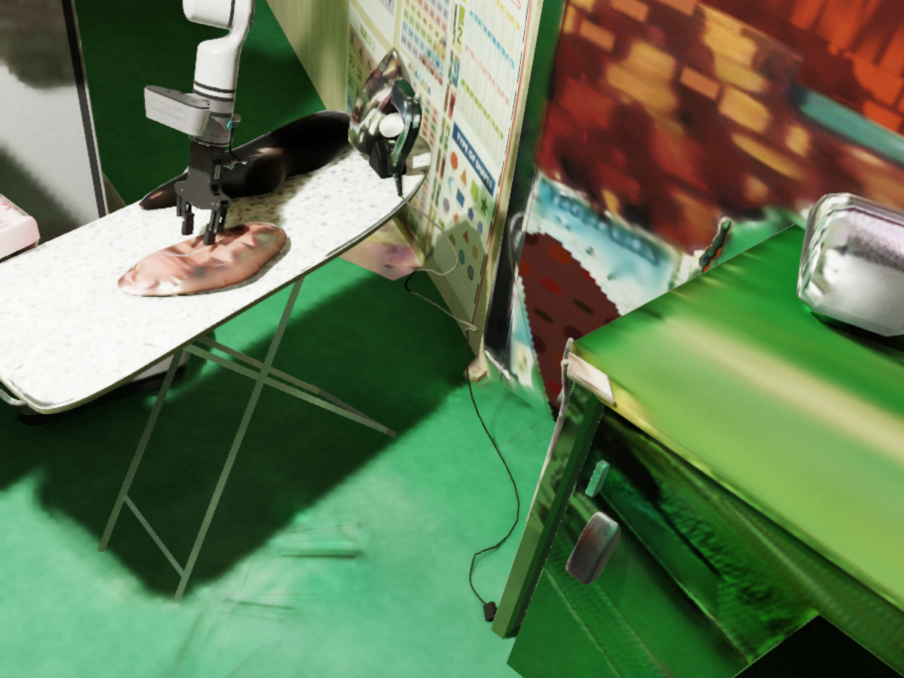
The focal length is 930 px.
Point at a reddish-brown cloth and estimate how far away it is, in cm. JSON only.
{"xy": [185, 274], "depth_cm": 139.6}
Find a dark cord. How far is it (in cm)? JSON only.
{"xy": [489, 615], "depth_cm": 190.8}
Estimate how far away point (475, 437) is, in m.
2.245
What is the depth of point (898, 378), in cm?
139.7
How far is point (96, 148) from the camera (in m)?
1.832
